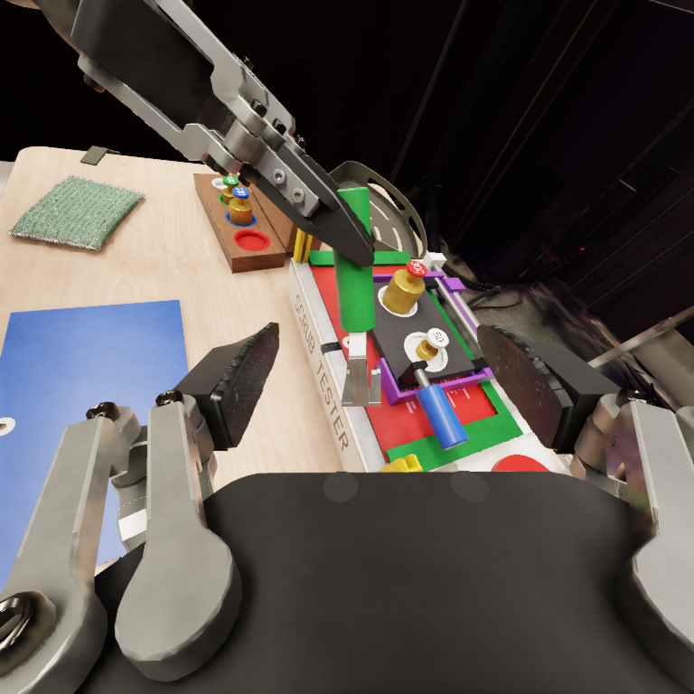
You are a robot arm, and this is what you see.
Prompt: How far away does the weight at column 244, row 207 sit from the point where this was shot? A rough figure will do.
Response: The weight at column 244, row 207 has a depth from the camera of 39 cm.

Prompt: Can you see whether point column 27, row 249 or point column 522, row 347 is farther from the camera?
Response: As for point column 27, row 249 and point column 522, row 347, the farther away is point column 27, row 249.

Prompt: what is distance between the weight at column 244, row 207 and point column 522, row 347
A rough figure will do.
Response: A straight line from the weight at column 244, row 207 to point column 522, row 347 would be 40 cm long.

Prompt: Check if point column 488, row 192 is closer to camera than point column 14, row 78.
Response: No.

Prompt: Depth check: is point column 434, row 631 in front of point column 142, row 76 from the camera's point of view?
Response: Yes.

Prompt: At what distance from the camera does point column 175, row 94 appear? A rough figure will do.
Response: Point column 175, row 94 has a depth from the camera of 10 cm.

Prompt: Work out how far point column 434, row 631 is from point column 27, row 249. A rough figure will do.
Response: Point column 27, row 249 lies at a distance from point column 434, row 631 of about 48 cm.

